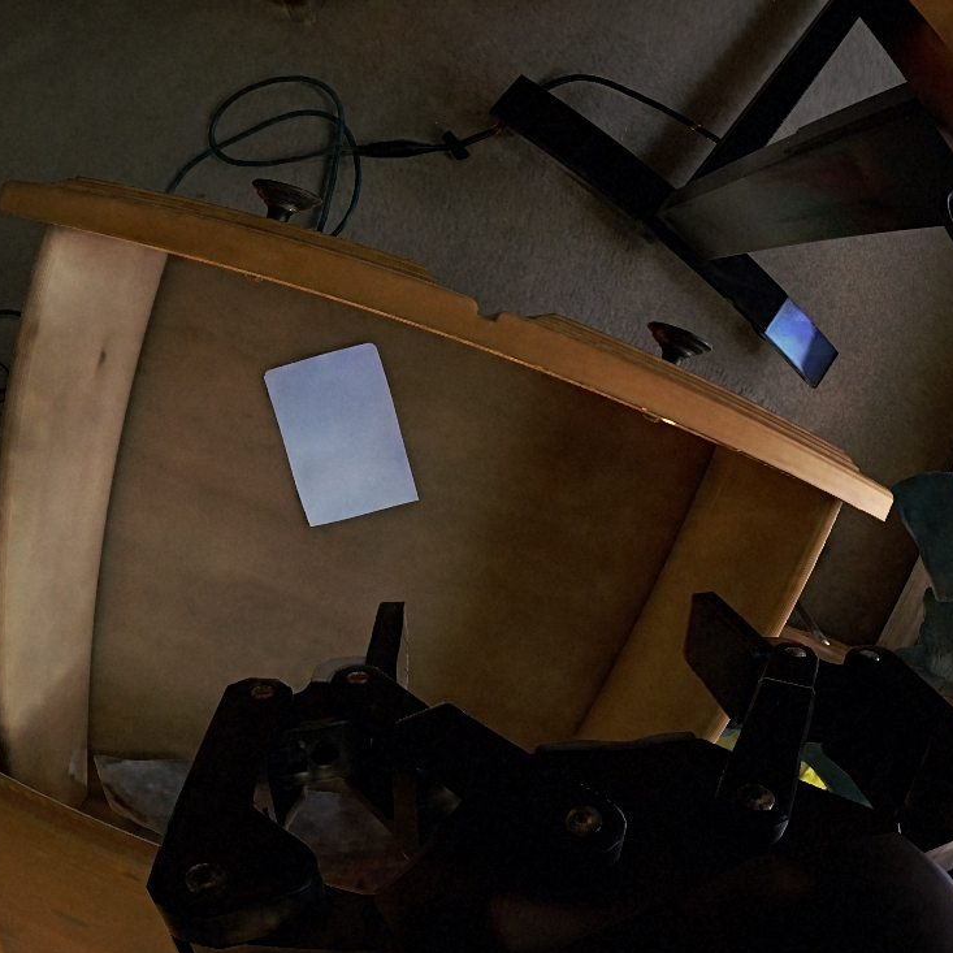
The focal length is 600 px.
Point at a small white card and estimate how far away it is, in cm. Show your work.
Position in the image: (356, 414)
Edges: (318, 355), (364, 513)
Span in the image = √((364 - 318)² + (513 - 355)²) = 165 px
True span ≈ 8.6 cm
Depth = focal length × true span / span in the image = 600 × 8.6 / 165 = 31.3 cm
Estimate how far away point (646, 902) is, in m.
0.060
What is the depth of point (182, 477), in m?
0.304
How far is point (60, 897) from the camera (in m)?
0.195
